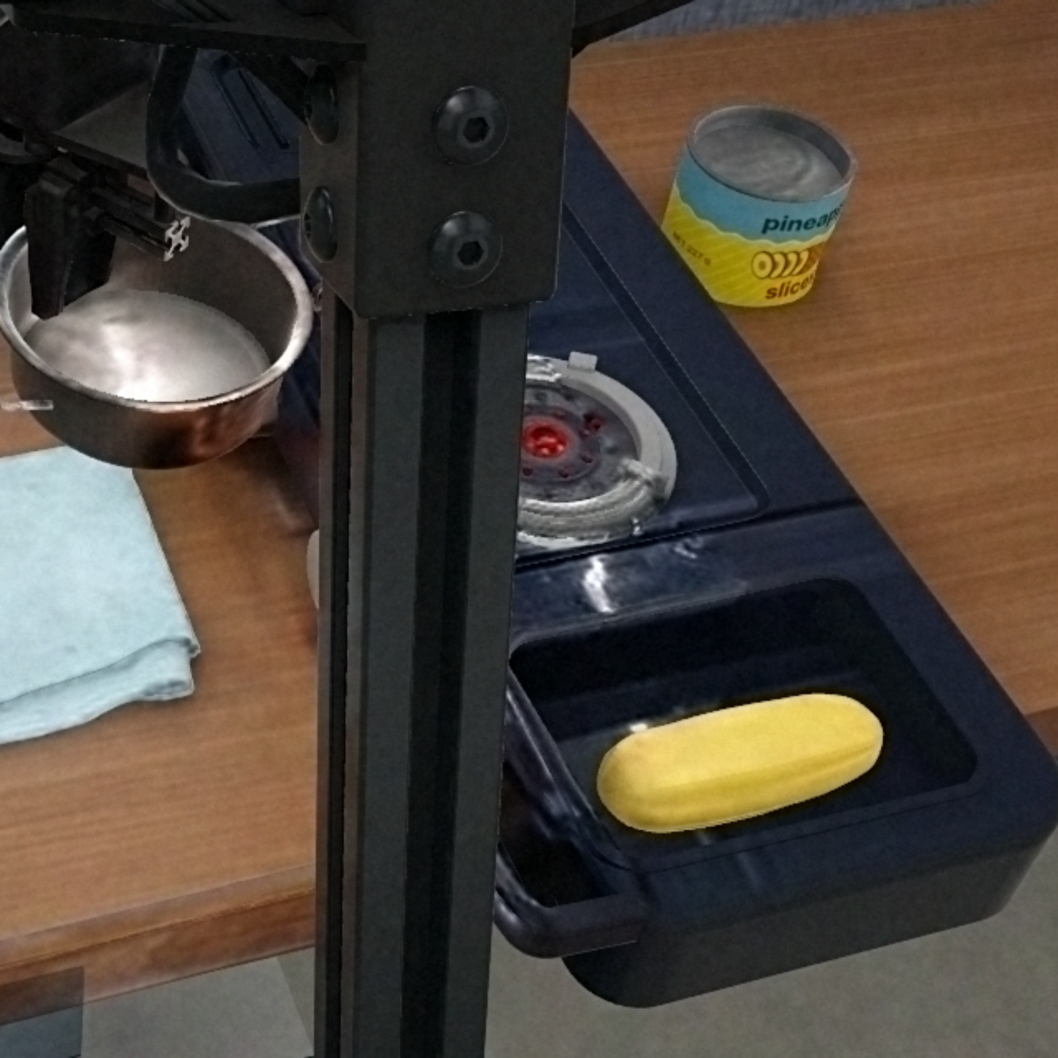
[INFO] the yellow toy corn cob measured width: 31 mm
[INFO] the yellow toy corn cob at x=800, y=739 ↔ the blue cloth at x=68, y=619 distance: 222 mm
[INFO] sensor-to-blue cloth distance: 615 mm
